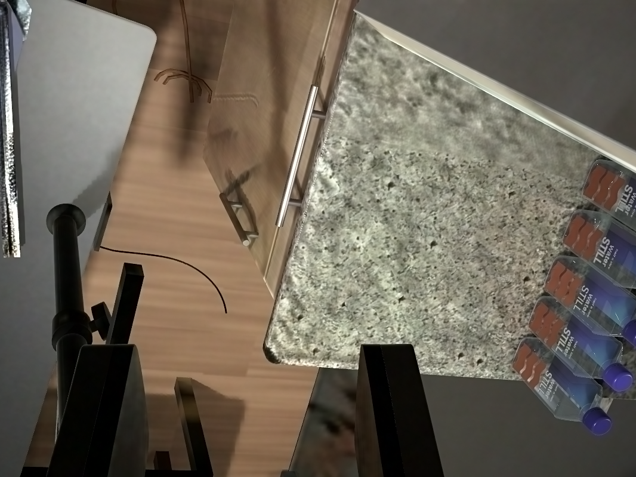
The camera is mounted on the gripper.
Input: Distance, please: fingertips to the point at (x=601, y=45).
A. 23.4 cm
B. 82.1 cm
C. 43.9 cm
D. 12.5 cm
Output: D
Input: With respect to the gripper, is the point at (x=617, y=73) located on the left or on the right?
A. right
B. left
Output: A
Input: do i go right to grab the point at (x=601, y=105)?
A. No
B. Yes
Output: B
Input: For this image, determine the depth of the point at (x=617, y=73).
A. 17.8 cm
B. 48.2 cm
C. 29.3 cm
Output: A
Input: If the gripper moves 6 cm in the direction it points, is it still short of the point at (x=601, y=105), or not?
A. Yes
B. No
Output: A
